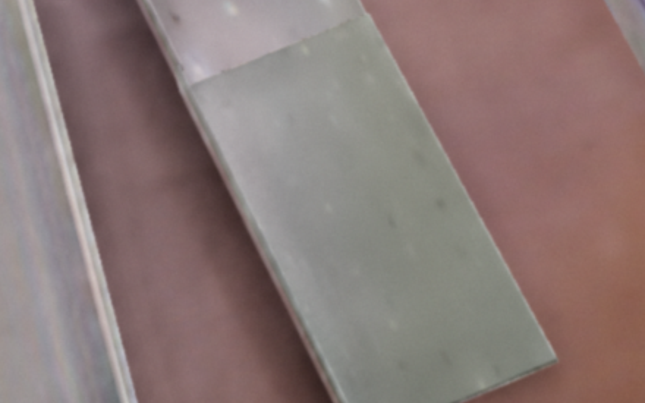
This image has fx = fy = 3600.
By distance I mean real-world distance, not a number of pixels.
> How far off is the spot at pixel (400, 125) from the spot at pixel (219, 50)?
3.5 centimeters.
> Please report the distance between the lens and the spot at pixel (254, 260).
56.9 centimeters.
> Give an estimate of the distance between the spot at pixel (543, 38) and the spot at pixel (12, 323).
9.9 centimeters.
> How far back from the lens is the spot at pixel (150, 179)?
58.1 centimeters.
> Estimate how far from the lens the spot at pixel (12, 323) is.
56.6 centimeters.
